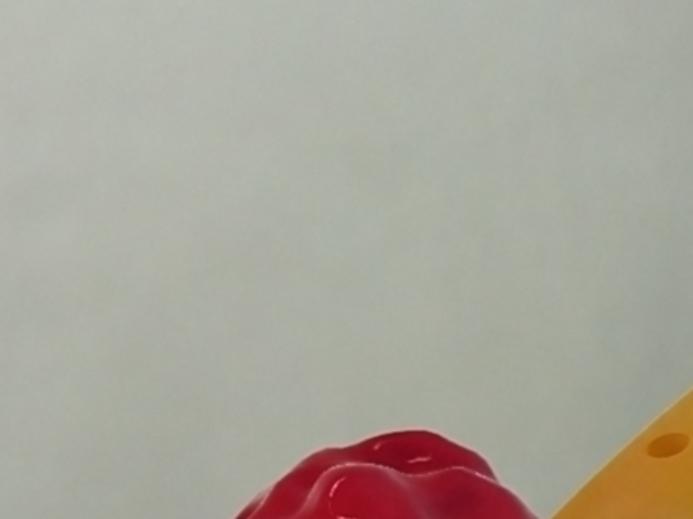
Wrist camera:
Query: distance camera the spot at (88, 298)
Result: around 18.4 inches
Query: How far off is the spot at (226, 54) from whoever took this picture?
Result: around 20.4 inches
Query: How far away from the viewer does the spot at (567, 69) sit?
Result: around 19.7 inches
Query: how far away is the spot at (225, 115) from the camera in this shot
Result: around 19.8 inches
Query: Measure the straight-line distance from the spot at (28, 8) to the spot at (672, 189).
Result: around 7.9 inches
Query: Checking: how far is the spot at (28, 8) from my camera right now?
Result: around 21.3 inches
